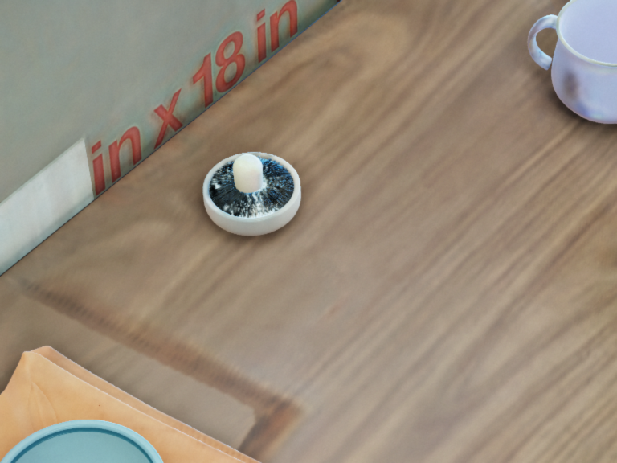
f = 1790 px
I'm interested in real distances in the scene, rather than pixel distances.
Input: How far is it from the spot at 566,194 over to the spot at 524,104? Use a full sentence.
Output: The real-world distance between the spot at 566,194 and the spot at 524,104 is approximately 65 mm.
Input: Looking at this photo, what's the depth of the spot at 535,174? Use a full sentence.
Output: Looking through the camera, the spot at 535,174 is about 853 mm away.
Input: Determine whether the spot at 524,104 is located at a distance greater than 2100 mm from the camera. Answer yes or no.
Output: no
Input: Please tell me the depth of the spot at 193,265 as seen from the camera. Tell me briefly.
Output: The spot at 193,265 is at a depth of 821 mm.
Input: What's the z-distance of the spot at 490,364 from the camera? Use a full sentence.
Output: The spot at 490,364 has a depth from the camera of 776 mm.
